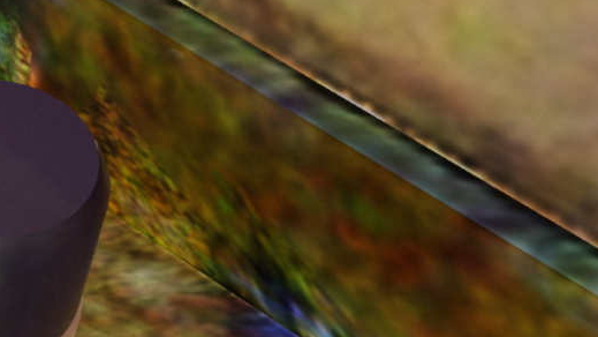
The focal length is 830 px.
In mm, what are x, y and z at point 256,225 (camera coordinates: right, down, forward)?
(-16, 21, 311)

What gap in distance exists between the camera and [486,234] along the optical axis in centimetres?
26.9

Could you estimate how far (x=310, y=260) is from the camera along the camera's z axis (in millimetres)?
309

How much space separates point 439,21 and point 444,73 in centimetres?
1.7

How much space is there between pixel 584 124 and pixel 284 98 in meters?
0.088

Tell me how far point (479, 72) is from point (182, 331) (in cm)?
14.7

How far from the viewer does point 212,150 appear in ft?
0.975

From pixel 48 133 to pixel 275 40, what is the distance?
14.7 centimetres

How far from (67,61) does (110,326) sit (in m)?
0.101

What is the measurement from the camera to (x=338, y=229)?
11.57 inches

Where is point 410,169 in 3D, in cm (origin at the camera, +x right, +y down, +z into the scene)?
(3.4, 0.0, 27.3)

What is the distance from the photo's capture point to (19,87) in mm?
149

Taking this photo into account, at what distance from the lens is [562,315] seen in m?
0.275

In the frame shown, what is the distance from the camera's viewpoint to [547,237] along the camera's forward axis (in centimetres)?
27.4

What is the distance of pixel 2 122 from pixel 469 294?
0.187 meters

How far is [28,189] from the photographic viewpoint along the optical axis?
13.5 cm

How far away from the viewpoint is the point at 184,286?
1.096 ft

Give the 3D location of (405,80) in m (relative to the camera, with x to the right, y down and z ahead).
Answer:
(0.032, -0.027, 0.271)
